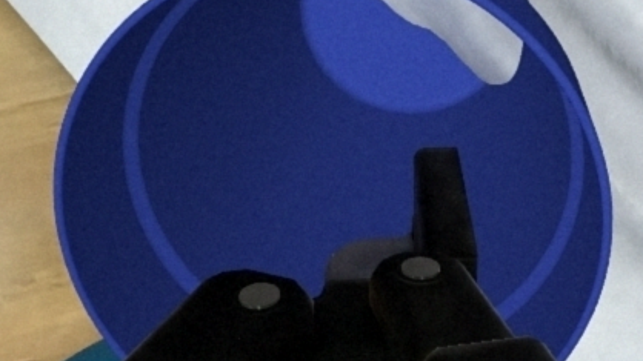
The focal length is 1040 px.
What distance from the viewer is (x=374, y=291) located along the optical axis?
0.12 m

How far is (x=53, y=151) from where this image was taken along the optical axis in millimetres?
342

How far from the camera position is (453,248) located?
13.0 centimetres

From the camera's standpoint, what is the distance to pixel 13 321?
37.1cm

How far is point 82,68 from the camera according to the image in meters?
0.32

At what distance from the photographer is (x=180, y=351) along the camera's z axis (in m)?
0.11

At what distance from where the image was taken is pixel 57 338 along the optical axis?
0.37 metres

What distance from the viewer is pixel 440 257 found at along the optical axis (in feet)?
0.41

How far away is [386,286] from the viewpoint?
0.387 ft
